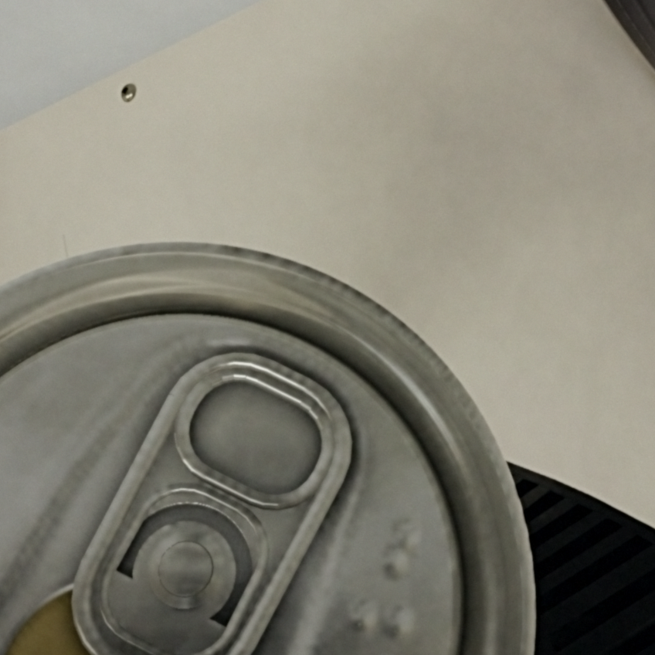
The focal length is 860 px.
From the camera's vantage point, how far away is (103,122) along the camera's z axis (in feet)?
1.827

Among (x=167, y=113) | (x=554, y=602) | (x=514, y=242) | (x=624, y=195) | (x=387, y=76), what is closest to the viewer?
(x=554, y=602)

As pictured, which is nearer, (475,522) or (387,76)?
(475,522)

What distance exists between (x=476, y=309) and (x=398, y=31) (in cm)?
15.4

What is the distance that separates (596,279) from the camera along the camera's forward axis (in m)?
0.351

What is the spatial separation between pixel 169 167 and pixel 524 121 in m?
0.223

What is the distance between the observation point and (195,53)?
51.8cm

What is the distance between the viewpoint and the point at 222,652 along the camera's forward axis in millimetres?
65

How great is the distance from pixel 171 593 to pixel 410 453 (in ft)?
0.071

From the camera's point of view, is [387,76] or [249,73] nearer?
[387,76]

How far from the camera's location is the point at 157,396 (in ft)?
0.235

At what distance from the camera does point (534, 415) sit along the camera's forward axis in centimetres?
35.5

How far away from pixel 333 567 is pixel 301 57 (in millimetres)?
433

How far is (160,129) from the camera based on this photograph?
0.524m

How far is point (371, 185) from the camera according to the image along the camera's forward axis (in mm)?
425

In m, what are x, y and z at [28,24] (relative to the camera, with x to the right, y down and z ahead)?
(-0.174, -0.176, 0.505)

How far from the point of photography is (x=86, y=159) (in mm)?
559

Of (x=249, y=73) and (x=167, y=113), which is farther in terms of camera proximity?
(x=167, y=113)

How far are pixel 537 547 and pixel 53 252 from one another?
508 millimetres

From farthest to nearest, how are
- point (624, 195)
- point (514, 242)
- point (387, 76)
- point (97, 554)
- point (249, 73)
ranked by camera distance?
point (249, 73) > point (387, 76) > point (514, 242) > point (624, 195) > point (97, 554)

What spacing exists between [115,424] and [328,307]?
0.065 ft

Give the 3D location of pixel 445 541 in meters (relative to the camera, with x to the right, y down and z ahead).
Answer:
(0.009, 0.017, 0.069)

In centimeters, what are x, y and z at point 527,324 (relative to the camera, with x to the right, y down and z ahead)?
(8.5, -0.1, 36.5)
